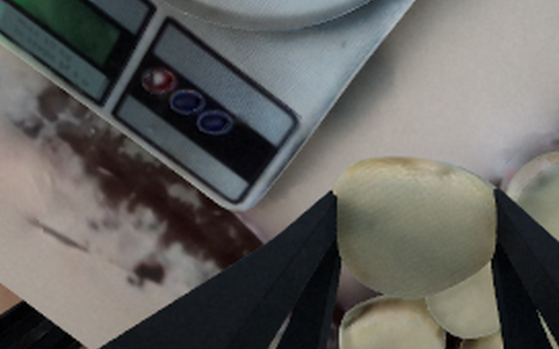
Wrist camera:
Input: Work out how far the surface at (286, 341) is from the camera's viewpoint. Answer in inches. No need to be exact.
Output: 4 inches from the camera.
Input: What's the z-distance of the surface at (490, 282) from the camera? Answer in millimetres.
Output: The surface at (490, 282) sits about 161 millimetres away.
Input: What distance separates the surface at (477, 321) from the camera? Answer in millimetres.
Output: The depth is 169 millimetres.
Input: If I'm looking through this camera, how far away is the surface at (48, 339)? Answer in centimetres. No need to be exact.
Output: 71 centimetres or so.
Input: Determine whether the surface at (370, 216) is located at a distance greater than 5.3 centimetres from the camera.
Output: Yep.
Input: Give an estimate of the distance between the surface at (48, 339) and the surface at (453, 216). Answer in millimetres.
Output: Around 716 millimetres, point to point.
